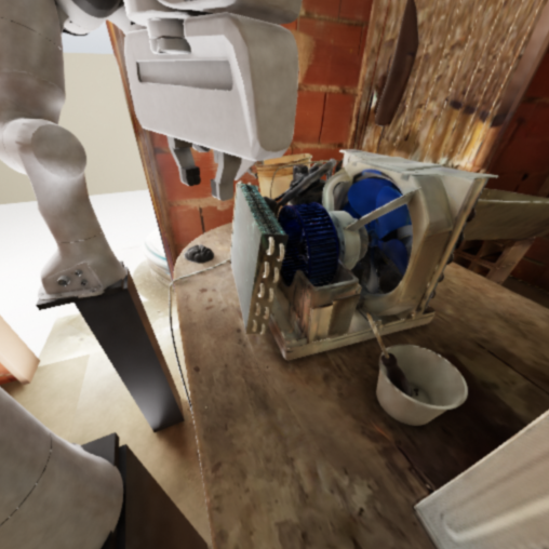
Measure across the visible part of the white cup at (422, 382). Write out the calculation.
True span ≈ 12.1 cm
Edges: (418, 425), (426, 349)
Span in pixels = √((426 − 418)² + (425 − 349)²) = 76 px
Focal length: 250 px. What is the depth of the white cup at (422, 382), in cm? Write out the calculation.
Depth = focal length × true span / span in pixels = 250 × 12.1 / 76 = 39.8 cm
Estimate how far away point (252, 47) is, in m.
0.142
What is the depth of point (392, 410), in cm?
39.1
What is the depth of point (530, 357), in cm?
49.4
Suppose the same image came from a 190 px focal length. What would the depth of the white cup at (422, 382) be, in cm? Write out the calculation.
Depth = focal length × true span / span in pixels = 190 × 12.1 / 76 = 30.2 cm
